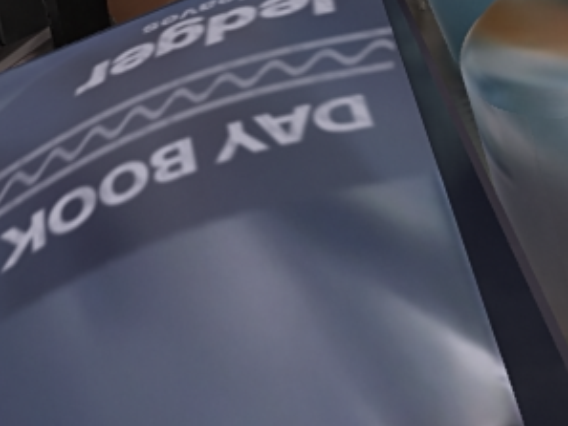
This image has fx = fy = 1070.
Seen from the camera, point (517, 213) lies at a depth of 31 cm.
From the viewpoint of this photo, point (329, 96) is 33 cm away.
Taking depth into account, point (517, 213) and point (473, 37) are 5 cm apart.
